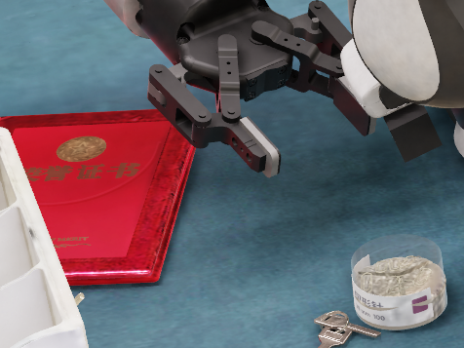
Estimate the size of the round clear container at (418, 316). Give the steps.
True span ≈ 5.8 cm
Edges: (352, 288), (444, 276)
Apparent span = sqrt((444 - 352)^2 + (288 - 276)^2) = 93 px
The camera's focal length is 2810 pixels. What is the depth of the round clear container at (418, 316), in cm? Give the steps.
Distance = focal length * true span / apparent span = 2810 * 5.8 / 93 = 175.2 cm
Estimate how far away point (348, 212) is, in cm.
189.2
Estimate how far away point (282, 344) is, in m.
1.77
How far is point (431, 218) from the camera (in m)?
1.88
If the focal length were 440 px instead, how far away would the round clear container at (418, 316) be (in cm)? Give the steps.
Distance = focal length * true span / apparent span = 440 * 5.8 / 93 = 27.4 cm
